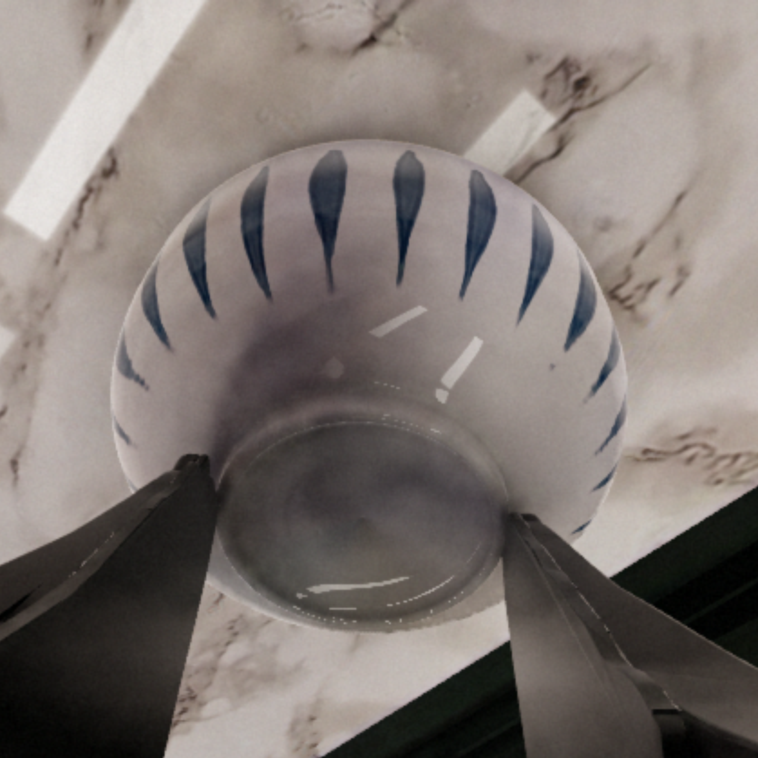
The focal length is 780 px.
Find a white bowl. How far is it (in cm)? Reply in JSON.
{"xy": [375, 467], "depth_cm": 14.1}
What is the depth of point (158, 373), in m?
0.143
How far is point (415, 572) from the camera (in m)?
0.155
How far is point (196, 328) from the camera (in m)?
0.138
